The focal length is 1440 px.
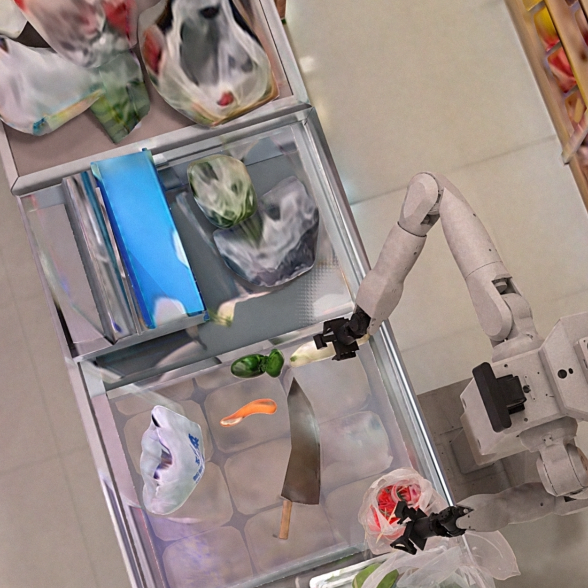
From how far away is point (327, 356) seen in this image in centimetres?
441.0

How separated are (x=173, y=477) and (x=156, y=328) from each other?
0.465 m

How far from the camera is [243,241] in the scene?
4.448 m

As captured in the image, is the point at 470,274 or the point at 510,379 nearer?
the point at 510,379

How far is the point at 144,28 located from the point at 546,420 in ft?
6.030

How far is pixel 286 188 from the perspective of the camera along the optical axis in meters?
4.498

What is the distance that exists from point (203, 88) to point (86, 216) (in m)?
0.552

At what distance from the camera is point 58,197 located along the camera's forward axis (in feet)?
14.678

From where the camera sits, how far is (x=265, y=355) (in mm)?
4389

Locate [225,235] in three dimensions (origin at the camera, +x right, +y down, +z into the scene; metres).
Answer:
(-0.214, -0.183, 4.465)

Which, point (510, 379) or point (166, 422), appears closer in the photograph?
point (510, 379)

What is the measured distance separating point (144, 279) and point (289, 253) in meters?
0.456

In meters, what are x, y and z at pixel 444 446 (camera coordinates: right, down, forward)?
(0.521, 0.530, 4.995)

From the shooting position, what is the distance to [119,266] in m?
4.336

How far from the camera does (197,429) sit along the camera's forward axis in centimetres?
431.8

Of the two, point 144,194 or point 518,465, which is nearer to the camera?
point 144,194

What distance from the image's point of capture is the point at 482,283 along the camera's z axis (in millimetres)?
3839
